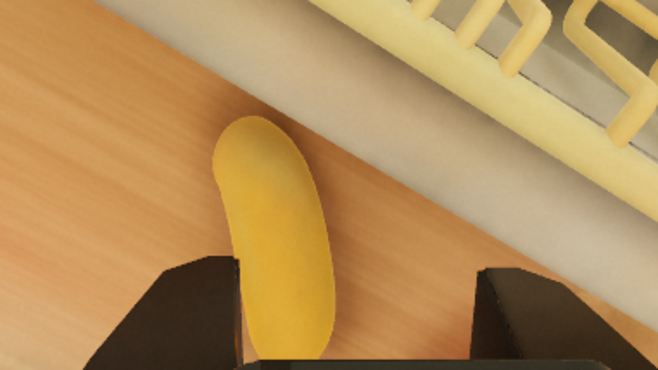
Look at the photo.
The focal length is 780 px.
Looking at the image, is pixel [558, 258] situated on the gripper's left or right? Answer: Confirmed: right.
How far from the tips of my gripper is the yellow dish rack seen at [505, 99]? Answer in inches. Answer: The gap is 1.7 inches.
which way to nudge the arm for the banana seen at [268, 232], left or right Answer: The banana seen at [268, 232]? left.
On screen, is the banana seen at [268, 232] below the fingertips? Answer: No.
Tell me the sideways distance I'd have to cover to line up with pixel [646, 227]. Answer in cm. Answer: It comes to 5.4 centimeters to the right.
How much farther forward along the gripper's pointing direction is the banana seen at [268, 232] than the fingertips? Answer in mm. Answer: It's 77 millimeters.
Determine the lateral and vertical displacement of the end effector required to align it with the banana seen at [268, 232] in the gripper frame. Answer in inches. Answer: The gripper should go 0.7 inches to the left and 0.8 inches down.
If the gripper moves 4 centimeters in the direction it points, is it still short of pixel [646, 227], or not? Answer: no
